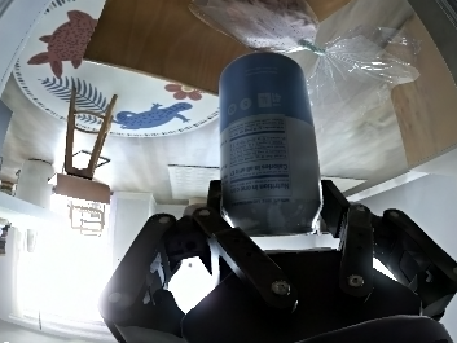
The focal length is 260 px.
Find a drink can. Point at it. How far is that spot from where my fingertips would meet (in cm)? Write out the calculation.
Where the fingertips would meet: at (269, 190), depth ≈ 16.9 cm
Drink can: at (282, 183), depth ≈ 13.2 cm
Forward = object depth − fingertip depth = 13.2 − 16.9 = -3.7 cm
Right of the fingertips ≈ 0.0 cm
Down from the fingertips ≈ -0.5 cm
Total distance = √(forward² + right² + down²) = √((-3.7)² + 0.0² + (-0.5)²) = 3.7 cm
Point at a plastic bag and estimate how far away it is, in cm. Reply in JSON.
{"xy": [281, 21], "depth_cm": 31.2}
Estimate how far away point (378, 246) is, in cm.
11.4
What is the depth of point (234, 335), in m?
0.06
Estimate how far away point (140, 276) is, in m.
0.08
